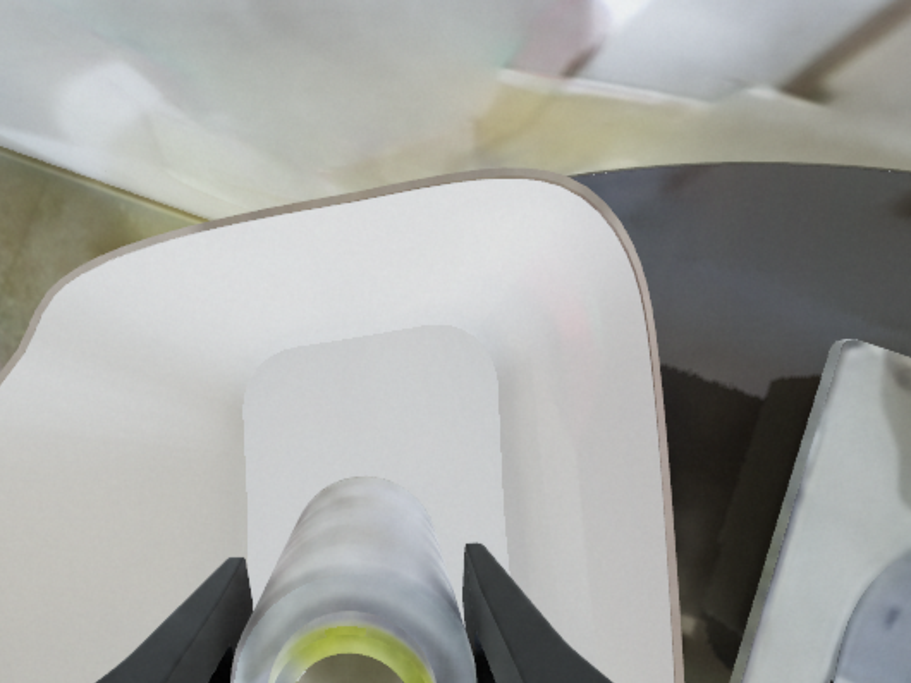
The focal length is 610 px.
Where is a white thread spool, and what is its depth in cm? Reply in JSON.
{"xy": [348, 635], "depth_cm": 8.7}
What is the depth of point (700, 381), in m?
0.262
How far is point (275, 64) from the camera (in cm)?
40.7
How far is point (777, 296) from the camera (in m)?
0.262
